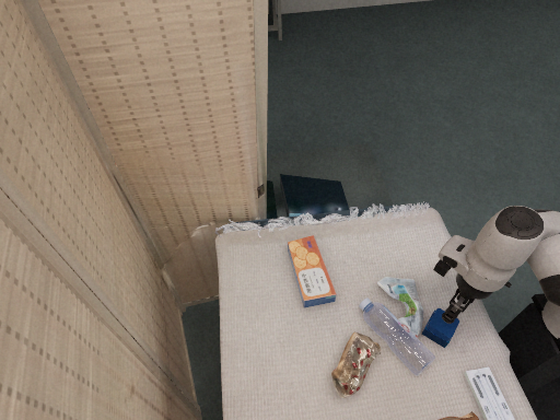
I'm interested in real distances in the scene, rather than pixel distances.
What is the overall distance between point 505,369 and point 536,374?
0.270m

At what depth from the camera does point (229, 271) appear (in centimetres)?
117.4

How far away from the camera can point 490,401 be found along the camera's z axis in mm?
918

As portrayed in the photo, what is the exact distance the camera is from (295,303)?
1103mm

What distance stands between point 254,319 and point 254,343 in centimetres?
6.6

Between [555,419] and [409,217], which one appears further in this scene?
[555,419]

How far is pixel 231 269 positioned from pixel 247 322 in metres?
0.175

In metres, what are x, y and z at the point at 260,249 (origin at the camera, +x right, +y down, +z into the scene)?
(-0.060, 0.124, 1.219)

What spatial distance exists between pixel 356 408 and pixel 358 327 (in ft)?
0.658

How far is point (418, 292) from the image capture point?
1113 mm

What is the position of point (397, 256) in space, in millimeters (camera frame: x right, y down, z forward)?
(357, 141, 1190)

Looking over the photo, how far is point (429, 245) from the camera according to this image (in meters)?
1.211

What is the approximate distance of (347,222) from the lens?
1275 mm

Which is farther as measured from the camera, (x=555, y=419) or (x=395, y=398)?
(x=555, y=419)

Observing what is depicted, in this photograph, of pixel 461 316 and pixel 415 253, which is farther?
pixel 415 253

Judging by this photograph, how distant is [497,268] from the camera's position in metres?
0.705

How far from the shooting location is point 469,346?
39.92 inches
